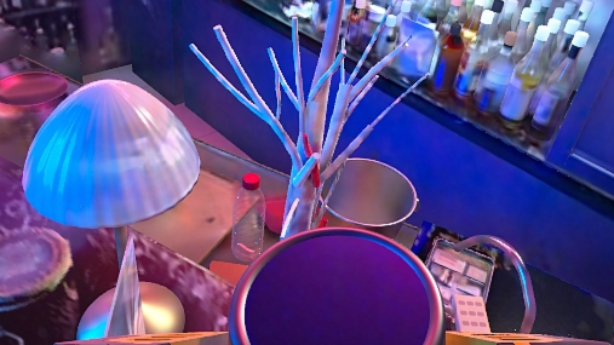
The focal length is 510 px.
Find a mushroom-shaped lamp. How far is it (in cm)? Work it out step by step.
Pixel: (130, 159)
Opposite edges: (57, 222), (164, 104)
Apparent size = sqrt((164 - 57)^2 + (222 - 104)^2) = 159 px
True size: about 12.3 cm
Distance from the camera = focal length * true size / apparent size = 510 * 12.3 / 159 = 39.5 cm
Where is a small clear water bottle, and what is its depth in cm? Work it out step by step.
Pixel: (246, 248)
Opposite edges: (232, 223), (263, 225)
Apparent size = sqrt((263 - 232)^2 + (225 - 223)^2) = 31 px
True size: about 5.8 cm
Distance from the camera = focal length * true size / apparent size = 510 * 5.8 / 31 = 95.4 cm
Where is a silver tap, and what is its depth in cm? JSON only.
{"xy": [527, 282], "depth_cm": 49.4}
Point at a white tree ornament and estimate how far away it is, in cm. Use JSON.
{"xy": [308, 179], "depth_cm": 41.5}
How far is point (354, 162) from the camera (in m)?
1.044
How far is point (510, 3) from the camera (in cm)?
170.1
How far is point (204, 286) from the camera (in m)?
0.633
